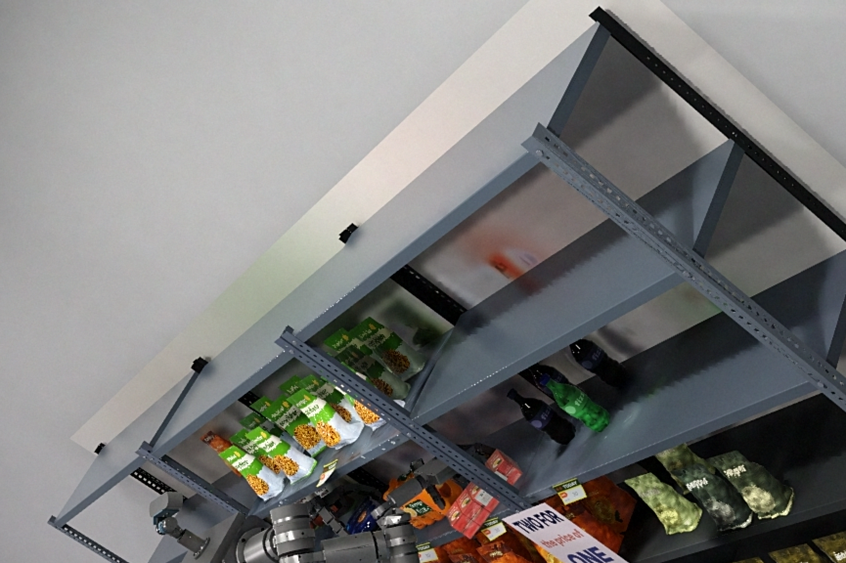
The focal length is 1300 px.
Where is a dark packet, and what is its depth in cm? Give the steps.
Location: (734, 464)
Edges: (729, 452), (786, 515)
Span in pixels = sqrt((786 - 729)^2 + (515 - 452)^2) = 85 px
True span ≈ 20.6 cm
Distance = focal length * true span / span in pixels = 1300 * 20.6 / 85 = 315.1 cm
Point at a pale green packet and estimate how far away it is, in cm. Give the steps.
Location: (665, 502)
Edges: (645, 474), (691, 530)
Span in pixels = sqrt((691 - 645)^2 + (530 - 474)^2) = 72 px
True span ≈ 19.6 cm
Distance = focal length * true span / span in pixels = 1300 * 19.6 / 72 = 353.9 cm
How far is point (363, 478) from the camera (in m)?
4.628
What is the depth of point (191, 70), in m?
3.258
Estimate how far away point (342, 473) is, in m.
3.788
